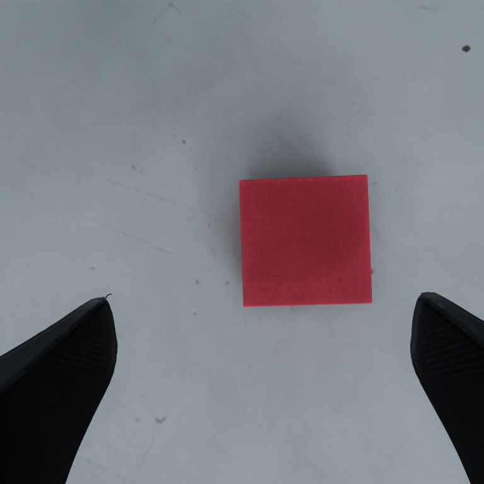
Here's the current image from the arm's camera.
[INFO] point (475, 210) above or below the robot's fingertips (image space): above
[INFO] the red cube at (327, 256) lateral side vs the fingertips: right
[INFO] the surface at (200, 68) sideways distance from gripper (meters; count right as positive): -0.032
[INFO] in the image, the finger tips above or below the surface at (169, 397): above
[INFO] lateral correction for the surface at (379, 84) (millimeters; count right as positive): 61
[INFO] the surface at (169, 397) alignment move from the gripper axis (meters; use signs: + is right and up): (-0.045, -0.085)
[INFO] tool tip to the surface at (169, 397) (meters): 0.112
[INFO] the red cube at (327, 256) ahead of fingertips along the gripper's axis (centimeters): 4.1
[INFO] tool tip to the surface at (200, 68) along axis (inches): 5.0
